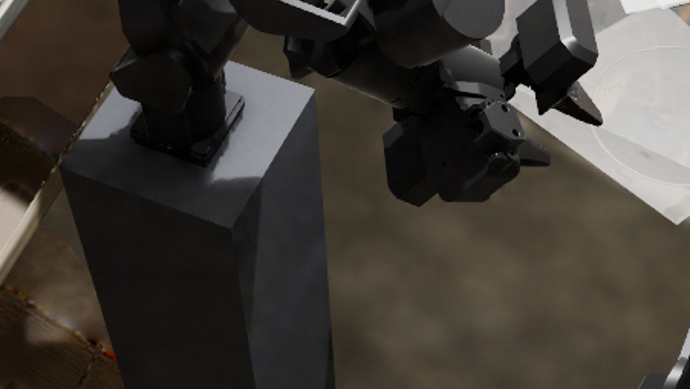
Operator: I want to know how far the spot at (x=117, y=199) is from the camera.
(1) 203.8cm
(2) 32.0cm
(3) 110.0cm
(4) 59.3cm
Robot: 3
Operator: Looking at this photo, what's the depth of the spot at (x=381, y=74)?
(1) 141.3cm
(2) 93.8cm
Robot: 2
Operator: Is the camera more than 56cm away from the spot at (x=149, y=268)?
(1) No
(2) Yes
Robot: 2
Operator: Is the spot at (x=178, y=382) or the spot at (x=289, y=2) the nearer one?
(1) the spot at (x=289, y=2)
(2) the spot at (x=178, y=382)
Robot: 1
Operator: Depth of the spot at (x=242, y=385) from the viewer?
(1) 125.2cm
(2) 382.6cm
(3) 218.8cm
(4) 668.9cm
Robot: 1
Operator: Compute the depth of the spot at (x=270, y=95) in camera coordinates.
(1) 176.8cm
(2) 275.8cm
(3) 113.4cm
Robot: 3
